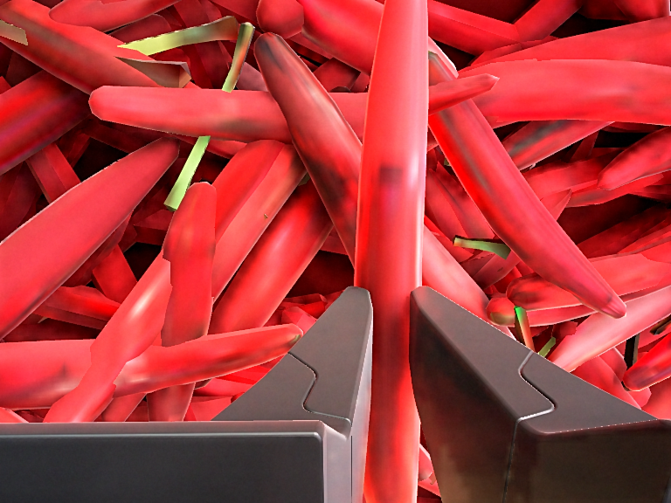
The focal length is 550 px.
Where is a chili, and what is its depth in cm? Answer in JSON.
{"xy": [511, 215], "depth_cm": 15.7}
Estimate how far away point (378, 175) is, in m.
0.098
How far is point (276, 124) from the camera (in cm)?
14.5
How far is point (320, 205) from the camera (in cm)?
15.8
